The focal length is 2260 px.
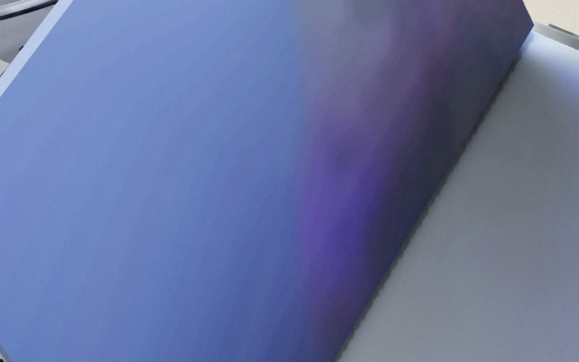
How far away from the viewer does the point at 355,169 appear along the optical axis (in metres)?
1.151

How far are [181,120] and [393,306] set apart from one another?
0.183m

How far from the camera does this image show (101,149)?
1.010 meters

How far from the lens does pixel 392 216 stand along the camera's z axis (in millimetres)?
1177

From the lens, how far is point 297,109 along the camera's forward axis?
1114 millimetres

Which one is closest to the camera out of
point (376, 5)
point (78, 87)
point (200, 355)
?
point (78, 87)

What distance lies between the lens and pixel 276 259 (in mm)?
1107

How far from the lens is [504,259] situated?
118.1 cm

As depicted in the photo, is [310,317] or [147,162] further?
[310,317]

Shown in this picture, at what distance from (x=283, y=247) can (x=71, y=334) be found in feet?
0.488

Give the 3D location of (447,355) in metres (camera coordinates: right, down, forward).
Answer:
(0.080, 0.089, 1.147)

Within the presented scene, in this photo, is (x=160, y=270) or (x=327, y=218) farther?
(x=327, y=218)

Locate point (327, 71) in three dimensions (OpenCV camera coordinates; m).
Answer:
(0.019, -0.055, 1.130)

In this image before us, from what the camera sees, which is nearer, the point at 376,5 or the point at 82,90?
the point at 82,90

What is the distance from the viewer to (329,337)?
1.142m

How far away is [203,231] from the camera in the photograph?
41.93 inches

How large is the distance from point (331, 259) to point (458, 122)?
127 millimetres

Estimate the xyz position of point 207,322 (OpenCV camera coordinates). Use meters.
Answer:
(-0.039, 0.067, 1.070)

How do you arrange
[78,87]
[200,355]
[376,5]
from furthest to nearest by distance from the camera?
[376,5], [200,355], [78,87]

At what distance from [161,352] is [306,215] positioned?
4.71 inches

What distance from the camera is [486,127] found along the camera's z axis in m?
1.235

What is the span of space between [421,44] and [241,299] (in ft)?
0.616
